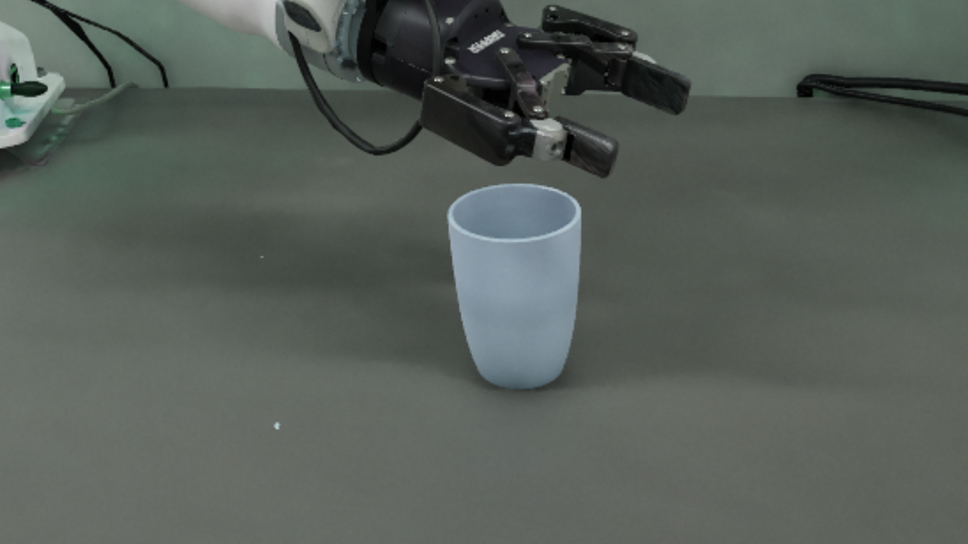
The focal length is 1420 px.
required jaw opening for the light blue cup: 7.1 cm
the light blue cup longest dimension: 12.2 cm
